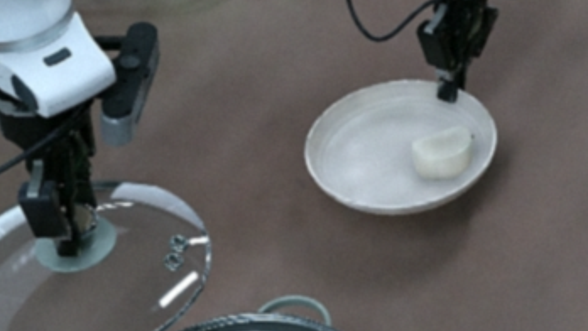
* **far object the point at (318,298) vs the clear glass pot lid at (14,287):** The point at (318,298)
* **the white plate at (377,120) distance from lens:** 166 cm
* **camera-to-point at (65,36) distance:** 117 cm
* **depth reading for the white half-round block at (457,144):** 156 cm
* **the point at (245,264) to the white plate at (377,120) dist:** 21 cm
* **depth reading for the point at (208,31):** 193 cm
* **point-to-point distance the clear glass pot lid at (14,287)–the white half-round block at (457,144):** 48 cm
